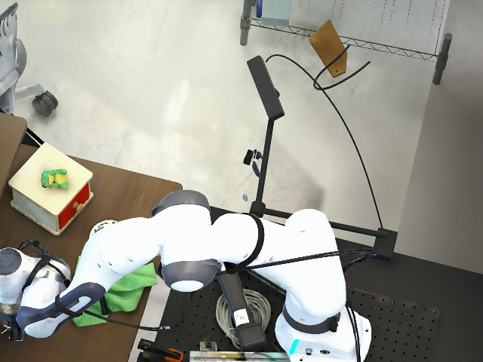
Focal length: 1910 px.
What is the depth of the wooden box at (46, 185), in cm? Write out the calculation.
True size ≈ 17.9 cm
Edges: (20, 168), (81, 209)
Size in pixels = √((81 - 20)² + (209 - 168)²) = 73 px
Depth = focal length · true size / size in pixels = 1910 · 17.9 / 73 = 468.3 cm
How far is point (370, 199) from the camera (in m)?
5.596
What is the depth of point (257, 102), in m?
5.742
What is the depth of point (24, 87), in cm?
558.1
